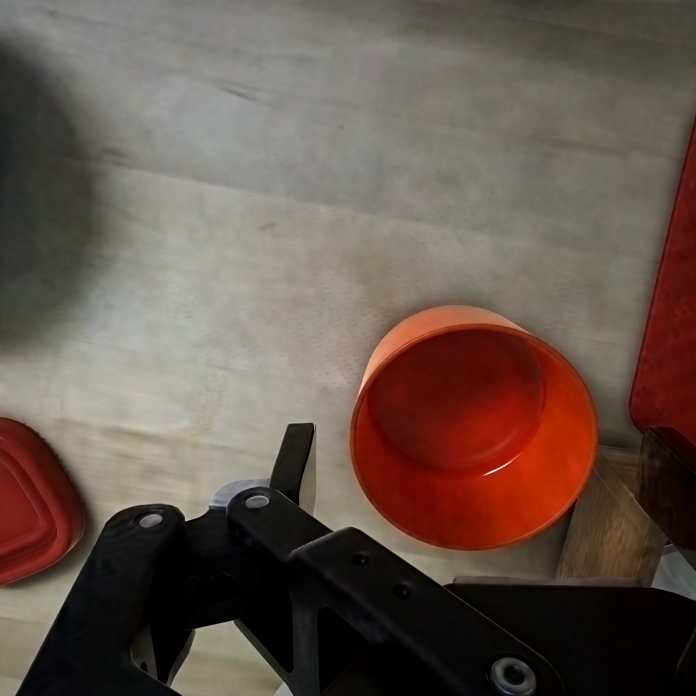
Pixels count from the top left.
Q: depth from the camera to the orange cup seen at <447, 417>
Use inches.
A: 8.4
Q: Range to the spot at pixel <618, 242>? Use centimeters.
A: 20.7
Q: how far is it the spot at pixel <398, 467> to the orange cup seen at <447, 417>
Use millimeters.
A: 26
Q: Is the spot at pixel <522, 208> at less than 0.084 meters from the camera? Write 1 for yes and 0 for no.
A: 0
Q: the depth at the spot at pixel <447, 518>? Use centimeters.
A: 19.6
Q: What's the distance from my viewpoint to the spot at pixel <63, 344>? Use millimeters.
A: 224
